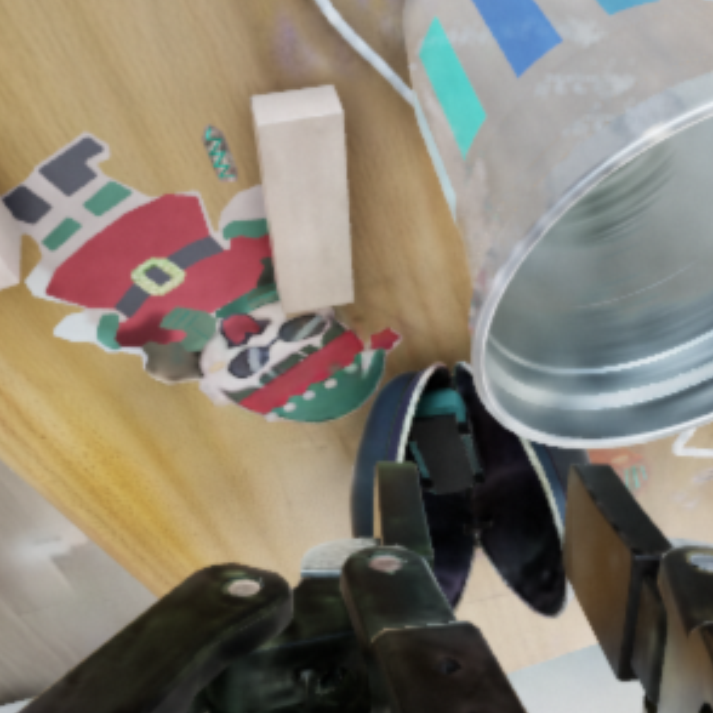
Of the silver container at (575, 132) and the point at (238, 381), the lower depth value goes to the silver container at (575, 132).
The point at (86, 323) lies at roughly 319 mm from the camera.
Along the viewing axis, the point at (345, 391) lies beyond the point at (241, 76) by 112 mm.
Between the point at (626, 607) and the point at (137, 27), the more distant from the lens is the point at (137, 27).
